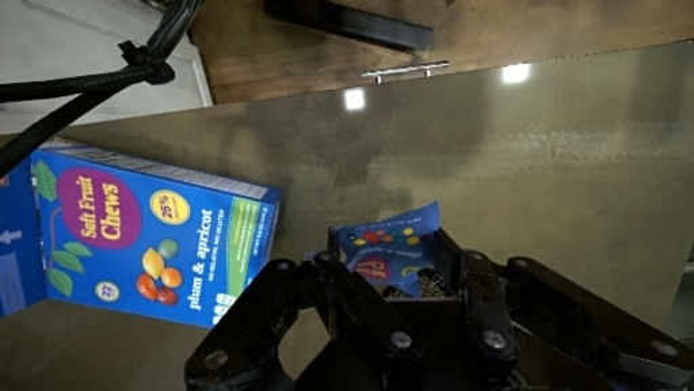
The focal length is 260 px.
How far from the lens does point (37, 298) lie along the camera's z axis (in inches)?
10.56

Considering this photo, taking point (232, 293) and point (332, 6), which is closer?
point (232, 293)

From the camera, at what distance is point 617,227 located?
35.1cm

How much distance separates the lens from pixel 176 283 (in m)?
0.28

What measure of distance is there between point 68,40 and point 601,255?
976mm

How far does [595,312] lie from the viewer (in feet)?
0.28

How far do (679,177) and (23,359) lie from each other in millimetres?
943

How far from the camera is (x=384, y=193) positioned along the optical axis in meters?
0.32

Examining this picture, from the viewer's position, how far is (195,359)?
6.8 cm

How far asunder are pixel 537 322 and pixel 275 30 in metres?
1.25

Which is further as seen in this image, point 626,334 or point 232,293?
point 232,293

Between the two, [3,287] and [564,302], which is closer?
[564,302]

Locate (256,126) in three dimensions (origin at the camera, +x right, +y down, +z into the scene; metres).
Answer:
(-0.102, -0.077, 0.290)

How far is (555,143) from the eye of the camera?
1.018 feet

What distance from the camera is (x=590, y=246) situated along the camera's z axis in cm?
35.8

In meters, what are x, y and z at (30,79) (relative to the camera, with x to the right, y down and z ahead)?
(-0.516, -0.189, 0.418)

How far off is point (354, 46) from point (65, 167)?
3.528 feet
